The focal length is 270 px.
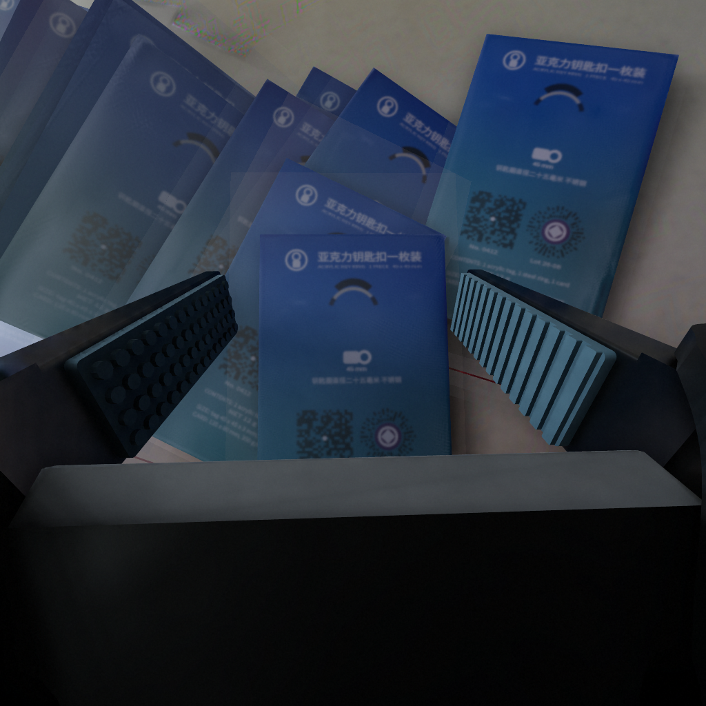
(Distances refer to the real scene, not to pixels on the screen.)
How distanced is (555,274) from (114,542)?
0.147 m

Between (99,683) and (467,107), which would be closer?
(99,683)

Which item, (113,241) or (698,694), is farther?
(113,241)

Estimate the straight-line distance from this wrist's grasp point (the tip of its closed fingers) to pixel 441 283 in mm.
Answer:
42

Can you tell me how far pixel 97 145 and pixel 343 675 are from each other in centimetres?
18.2

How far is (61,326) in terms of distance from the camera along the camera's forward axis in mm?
119

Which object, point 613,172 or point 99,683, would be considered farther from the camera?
point 613,172

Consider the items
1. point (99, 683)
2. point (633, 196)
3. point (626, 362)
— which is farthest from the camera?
point (633, 196)

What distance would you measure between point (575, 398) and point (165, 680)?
0.202 ft

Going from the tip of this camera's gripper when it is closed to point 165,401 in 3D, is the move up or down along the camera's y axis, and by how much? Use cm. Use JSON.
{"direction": "down", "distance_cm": 3.5}

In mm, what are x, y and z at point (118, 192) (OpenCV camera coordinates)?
(-104, -71, 118)

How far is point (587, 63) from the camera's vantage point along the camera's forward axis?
0.118 metres

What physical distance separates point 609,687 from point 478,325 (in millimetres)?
80

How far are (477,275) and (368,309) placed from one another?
0.043m

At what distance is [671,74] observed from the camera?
0.113 meters

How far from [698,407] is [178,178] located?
0.568 feet

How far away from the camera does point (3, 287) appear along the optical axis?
112 mm

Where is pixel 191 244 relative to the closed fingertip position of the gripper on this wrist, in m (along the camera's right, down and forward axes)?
(-0.072, -0.026, 0.014)

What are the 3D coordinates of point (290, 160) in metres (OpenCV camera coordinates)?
(-0.028, -0.086, 0.120)

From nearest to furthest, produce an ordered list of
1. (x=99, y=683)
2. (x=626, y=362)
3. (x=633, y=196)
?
1. (x=99, y=683)
2. (x=626, y=362)
3. (x=633, y=196)

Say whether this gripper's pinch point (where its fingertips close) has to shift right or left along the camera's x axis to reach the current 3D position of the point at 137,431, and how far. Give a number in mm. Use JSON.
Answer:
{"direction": "left", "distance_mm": 39}

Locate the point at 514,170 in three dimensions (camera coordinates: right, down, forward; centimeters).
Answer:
(7.2, -8.1, 11.9)

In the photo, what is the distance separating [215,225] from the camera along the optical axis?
0.406ft

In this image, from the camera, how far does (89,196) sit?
0.116 m

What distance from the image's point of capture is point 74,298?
0.390 ft

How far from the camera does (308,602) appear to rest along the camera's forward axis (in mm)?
15

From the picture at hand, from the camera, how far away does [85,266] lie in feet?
0.388
